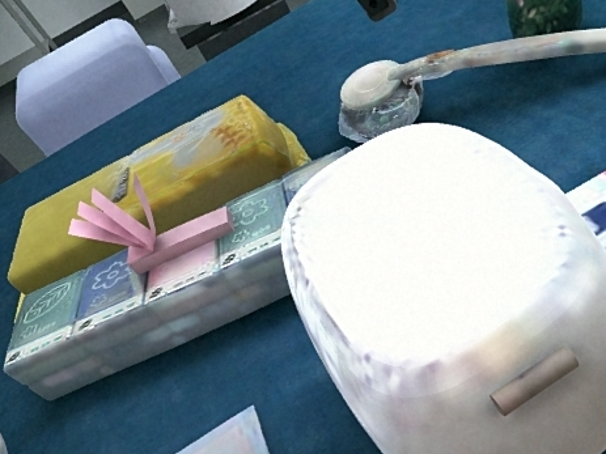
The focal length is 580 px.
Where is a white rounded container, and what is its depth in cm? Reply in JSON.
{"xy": [446, 332], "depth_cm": 19.1}
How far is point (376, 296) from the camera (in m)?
0.211
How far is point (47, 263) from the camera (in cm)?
47.3
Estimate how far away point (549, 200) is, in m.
0.214
